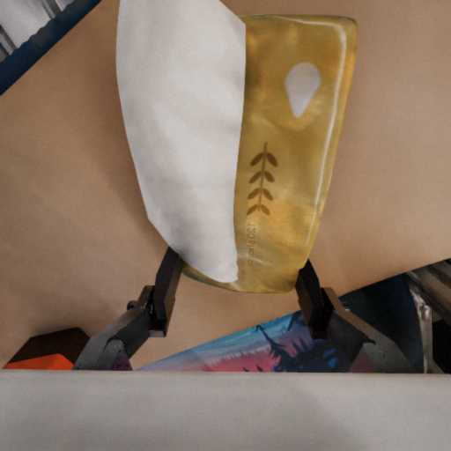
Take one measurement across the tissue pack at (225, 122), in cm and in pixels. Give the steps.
Real size ≈ 12.6 cm
Edge pixels: (205, 283), (239, 15)
Size in pixels = √((239 − 205)² + (283 − 15)²) = 270 px
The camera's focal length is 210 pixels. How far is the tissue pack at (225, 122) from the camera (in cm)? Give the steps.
Distance = focal length × real size / size in pixels = 210 × 12.6 / 270 = 9.8 cm
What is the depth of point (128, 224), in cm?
17.9
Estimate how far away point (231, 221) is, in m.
0.112
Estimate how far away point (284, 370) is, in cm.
30.7
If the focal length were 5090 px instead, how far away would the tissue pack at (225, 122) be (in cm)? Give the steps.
Distance = focal length × real size / size in pixels = 5090 × 12.6 / 270 = 237.5 cm
